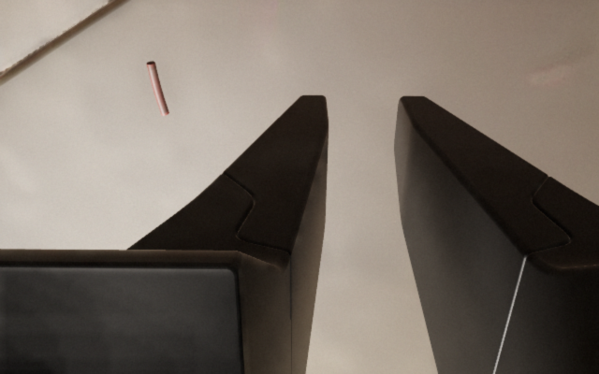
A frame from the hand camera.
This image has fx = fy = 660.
Which one is deeper in the image, pixel (268, 240) or the red offcut located at (159, 95)?
The red offcut located at (159, 95).
If you stretched a string from the red offcut located at (159, 95) straight to pixel (415, 85), how long would it be?
6.5 cm.
How far into the scene is pixel (298, 367), counting from the camera?
7.7 cm.
Is pixel (36, 141) farther from the camera than pixel (269, 131)? Yes or no?
Yes.
Determine the distance from pixel (268, 240) to pixel (36, 141).
13.8 cm.
